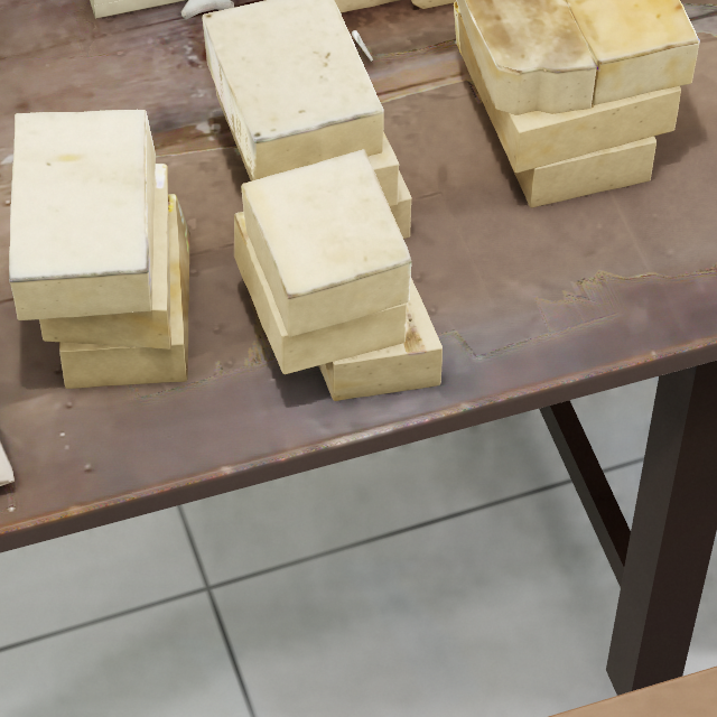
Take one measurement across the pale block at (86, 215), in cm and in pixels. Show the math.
Actual span ≈ 9.9 cm
Opposite edges: (11, 215), (153, 215)
Span in pixels = 153 - 11 = 142 px
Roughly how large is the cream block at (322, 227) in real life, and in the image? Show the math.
Actual span ≈ 11.4 cm
Opposite edges: (302, 167), (353, 319)
Span in pixels = √((353 - 302)² + (319 - 167)²) = 160 px
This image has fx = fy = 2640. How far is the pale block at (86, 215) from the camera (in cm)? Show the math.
Distance = focal length · actual span / span in pixels = 2640 · 9.9 / 142 = 184.1 cm
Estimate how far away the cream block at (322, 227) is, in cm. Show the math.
Distance = focal length · actual span / span in pixels = 2640 · 11.4 / 160 = 188.1 cm
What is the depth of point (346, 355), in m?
1.88
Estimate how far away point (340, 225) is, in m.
1.82
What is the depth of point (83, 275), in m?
1.79
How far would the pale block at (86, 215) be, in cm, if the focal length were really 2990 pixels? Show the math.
Distance = focal length · actual span / span in pixels = 2990 · 9.9 / 142 = 208.5 cm
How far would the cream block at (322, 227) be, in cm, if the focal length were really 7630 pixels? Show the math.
Distance = focal length · actual span / span in pixels = 7630 · 11.4 / 160 = 543.6 cm
